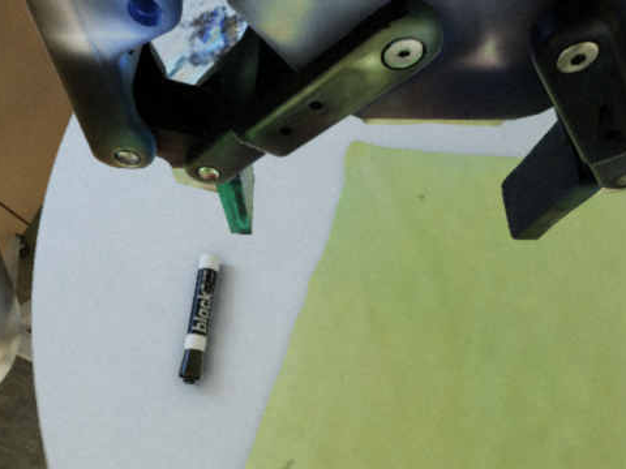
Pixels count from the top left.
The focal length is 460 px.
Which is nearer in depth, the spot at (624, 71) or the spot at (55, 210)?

spot at (624, 71)

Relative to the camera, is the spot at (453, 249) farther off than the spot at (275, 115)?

yes

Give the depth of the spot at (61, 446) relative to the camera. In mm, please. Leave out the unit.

389

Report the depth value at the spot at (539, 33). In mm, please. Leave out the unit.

73

